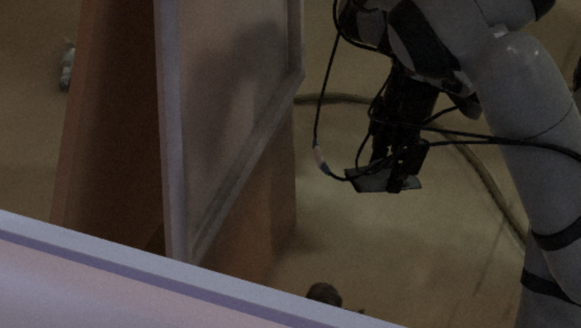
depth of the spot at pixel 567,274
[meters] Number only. 3.56
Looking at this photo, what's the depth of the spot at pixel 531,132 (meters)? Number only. 3.52
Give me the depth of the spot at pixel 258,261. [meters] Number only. 4.03
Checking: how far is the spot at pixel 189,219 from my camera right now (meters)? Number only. 3.59
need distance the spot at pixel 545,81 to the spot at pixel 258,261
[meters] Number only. 0.68
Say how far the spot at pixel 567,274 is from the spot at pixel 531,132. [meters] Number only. 0.19
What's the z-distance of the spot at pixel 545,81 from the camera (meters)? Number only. 3.50
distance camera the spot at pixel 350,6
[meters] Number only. 3.89
